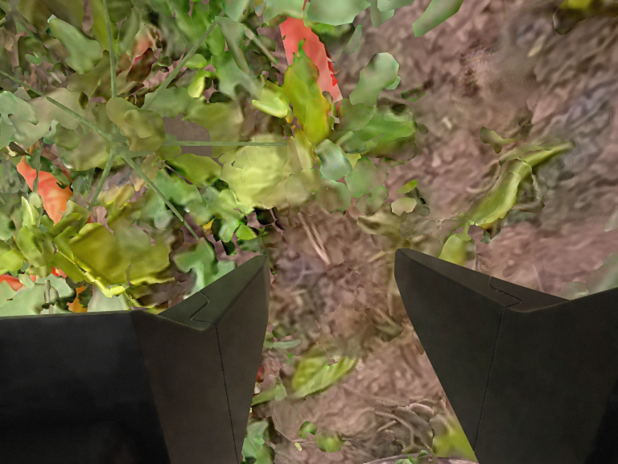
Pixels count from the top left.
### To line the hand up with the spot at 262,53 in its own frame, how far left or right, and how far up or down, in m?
0.028 left, 0.076 up

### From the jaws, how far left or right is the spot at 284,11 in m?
0.015 left

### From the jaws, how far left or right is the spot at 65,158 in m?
0.127 left

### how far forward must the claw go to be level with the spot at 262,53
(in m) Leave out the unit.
0.086

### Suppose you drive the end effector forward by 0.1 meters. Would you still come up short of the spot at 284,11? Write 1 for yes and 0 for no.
0

